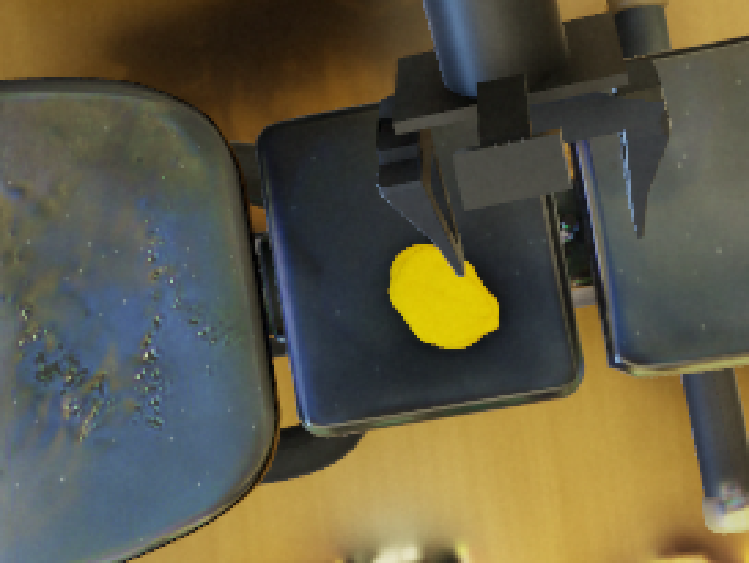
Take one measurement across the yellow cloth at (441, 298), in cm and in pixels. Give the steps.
Real size ≈ 8.4 cm
Edges: (406, 247), (472, 342)
Apparent size = sqrt((472 - 406)^2 + (342 - 247)^2) = 116 px
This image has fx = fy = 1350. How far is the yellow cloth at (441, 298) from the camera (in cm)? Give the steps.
Depth = focal length * real size / apparent size = 1350 * 8.4 / 116 = 97.8 cm
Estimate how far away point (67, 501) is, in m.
0.985
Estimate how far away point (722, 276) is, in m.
0.979
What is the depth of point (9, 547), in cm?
97.9
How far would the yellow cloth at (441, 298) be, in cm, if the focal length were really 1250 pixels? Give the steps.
Depth = focal length * real size / apparent size = 1250 * 8.4 / 116 = 90.5 cm
